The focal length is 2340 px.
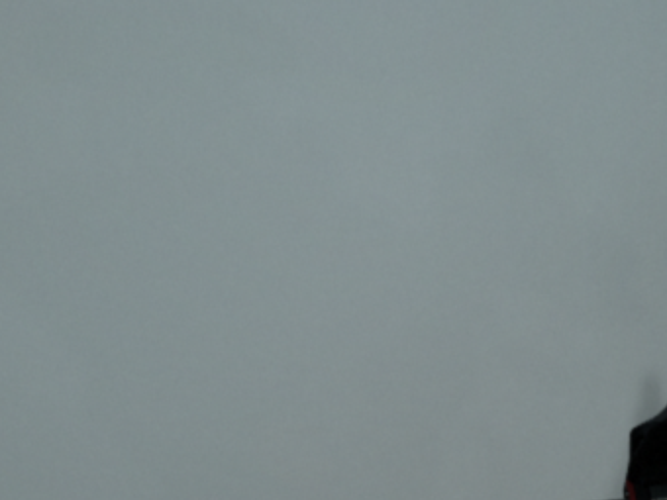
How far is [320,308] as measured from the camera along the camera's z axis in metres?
0.93

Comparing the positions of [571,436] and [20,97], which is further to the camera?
[20,97]

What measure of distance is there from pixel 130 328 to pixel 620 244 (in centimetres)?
19.7

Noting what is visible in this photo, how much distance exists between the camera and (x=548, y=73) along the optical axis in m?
0.94

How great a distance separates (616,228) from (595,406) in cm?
7.2

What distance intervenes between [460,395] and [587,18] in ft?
0.54

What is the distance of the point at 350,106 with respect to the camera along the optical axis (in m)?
0.95

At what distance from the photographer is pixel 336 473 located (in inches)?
35.64

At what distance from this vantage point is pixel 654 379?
35.38 inches

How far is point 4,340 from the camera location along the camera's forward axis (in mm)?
942

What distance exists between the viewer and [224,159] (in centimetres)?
95.2

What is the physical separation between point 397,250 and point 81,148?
14.0cm

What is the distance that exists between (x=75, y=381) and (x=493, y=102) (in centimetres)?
20.1

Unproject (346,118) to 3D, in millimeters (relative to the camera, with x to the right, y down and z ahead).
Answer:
(5, -53, 950)

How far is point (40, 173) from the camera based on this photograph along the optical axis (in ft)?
3.16

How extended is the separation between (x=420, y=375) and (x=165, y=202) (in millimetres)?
128

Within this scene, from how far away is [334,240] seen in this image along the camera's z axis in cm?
93.4

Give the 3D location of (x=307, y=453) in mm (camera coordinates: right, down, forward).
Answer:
(-10, 79, 909)

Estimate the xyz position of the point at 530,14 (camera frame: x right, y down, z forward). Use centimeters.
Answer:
(8.0, -9.6, 95.2)

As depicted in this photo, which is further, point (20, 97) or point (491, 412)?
point (20, 97)
